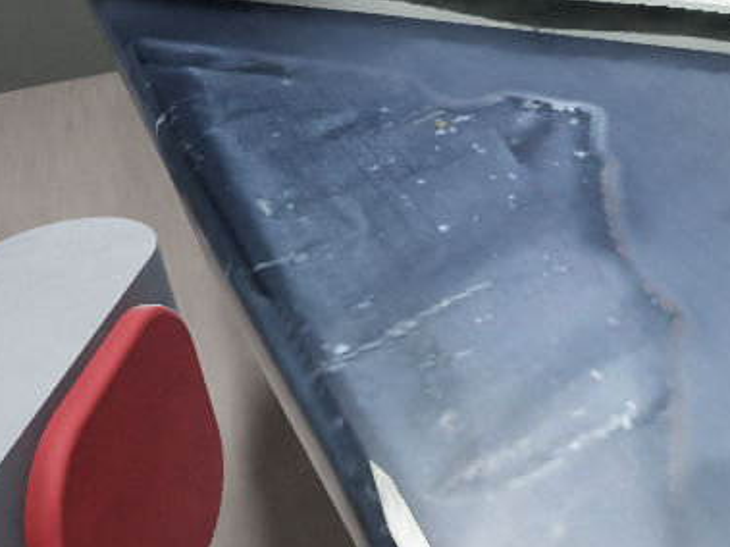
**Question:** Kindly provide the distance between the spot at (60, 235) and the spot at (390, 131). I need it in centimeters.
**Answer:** 11.9 cm

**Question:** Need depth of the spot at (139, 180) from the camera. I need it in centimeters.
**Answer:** 161.7 cm

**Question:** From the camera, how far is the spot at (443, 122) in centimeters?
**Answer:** 19.1 cm

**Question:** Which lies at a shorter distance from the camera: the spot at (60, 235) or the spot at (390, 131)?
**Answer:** the spot at (60, 235)

